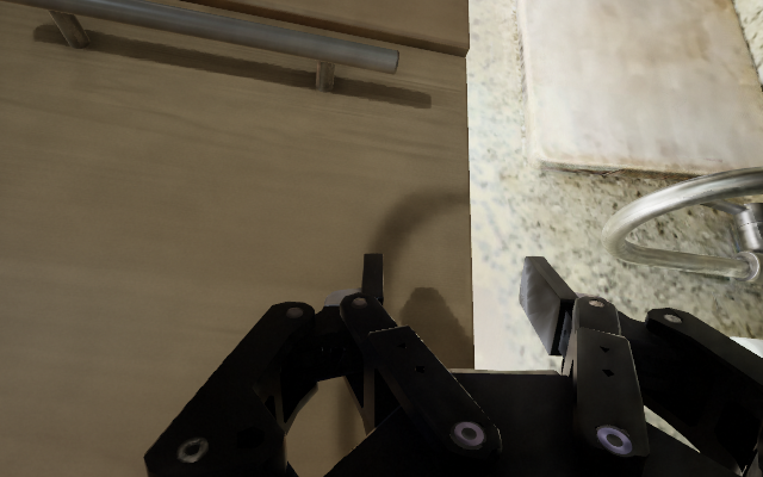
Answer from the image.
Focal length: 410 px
how far till the fingertips are even with pixel (221, 194)
No need to be exact. Don't use digits.
=> Four centimetres.
Would the gripper still be short of pixel (149, 141) after advancing 12 centimetres in the direction it points?
=> No.
Please give the horizontal and the vertical move that line up the jaws with pixel (221, 194). No need to be exact. Don't use digits.
=> Eleven centimetres to the left, then two centimetres up.
Tell me the sideways offset of pixel (149, 141) relative to the end effector. No need to be exact. Don't use digits.
=> Fourteen centimetres to the left.
How does the arm need to move the fingertips, in the gripper frame, to reach pixel (255, 42)? No need to be exact. Don't use digits.
=> Nine centimetres to the left, then nine centimetres up, then seven centimetres forward.
